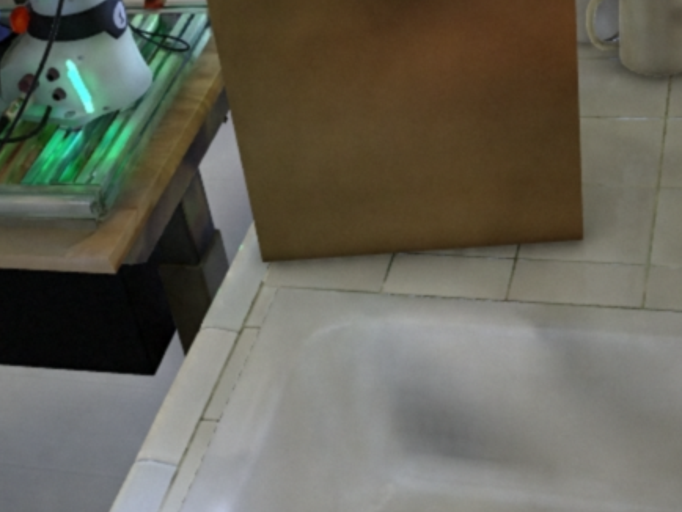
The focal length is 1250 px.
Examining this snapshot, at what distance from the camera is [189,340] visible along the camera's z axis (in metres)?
1.886

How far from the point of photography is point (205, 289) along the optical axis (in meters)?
1.810

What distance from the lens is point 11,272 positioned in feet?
5.843

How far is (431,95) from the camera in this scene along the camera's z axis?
40.55 inches

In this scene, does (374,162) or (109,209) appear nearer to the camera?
(374,162)

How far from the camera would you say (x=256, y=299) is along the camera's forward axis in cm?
112.7

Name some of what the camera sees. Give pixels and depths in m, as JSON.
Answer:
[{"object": "brown paper bag", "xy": [436, 32], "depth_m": 0.991}]

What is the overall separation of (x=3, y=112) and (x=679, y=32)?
858 millimetres

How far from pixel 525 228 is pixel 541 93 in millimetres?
142

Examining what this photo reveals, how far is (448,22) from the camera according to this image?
98.5 centimetres

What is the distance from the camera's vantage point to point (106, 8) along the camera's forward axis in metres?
1.579

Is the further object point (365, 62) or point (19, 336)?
point (19, 336)

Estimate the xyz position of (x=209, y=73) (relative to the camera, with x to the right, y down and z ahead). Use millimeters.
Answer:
(-186, -259, 1768)

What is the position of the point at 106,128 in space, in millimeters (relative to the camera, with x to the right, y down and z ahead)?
(-320, -174, 1694)

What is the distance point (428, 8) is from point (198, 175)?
2.788 feet

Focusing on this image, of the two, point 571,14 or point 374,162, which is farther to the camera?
point 374,162

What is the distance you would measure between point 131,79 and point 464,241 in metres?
0.680

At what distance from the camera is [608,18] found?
1.360m
